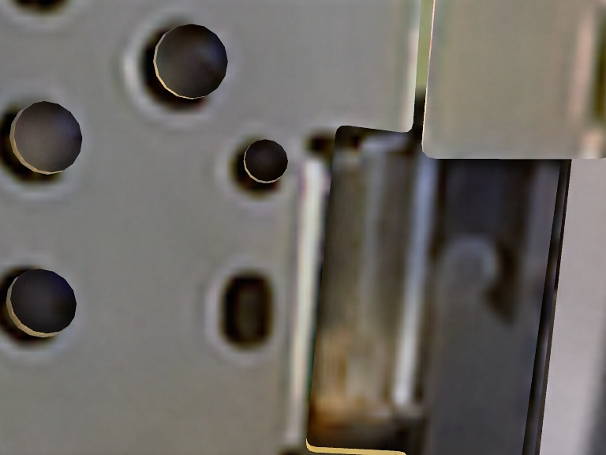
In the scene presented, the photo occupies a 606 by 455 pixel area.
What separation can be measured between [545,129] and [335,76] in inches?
0.60

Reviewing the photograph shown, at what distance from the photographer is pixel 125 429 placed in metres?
0.074

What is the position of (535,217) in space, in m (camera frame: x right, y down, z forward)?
(0.019, -0.001, 0.078)

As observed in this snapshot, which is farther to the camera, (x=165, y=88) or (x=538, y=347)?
(x=538, y=347)

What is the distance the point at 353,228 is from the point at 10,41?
0.030 m

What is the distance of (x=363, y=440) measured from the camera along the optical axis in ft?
0.268

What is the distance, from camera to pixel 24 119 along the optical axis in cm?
7.8

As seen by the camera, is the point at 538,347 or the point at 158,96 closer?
the point at 158,96

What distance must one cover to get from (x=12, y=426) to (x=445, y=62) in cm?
4.2

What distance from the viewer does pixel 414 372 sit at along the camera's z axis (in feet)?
0.265

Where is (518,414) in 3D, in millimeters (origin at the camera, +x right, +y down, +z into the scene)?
(18, 16, 81)

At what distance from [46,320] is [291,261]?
24 millimetres

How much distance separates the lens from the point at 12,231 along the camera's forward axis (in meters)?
0.071

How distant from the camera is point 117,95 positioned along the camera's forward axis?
69 millimetres

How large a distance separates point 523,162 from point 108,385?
37mm

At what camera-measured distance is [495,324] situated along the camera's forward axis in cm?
8.0

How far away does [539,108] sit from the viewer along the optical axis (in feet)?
0.222

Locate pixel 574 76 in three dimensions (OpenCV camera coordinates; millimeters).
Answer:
(19, -11, 67)

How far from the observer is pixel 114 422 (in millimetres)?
73
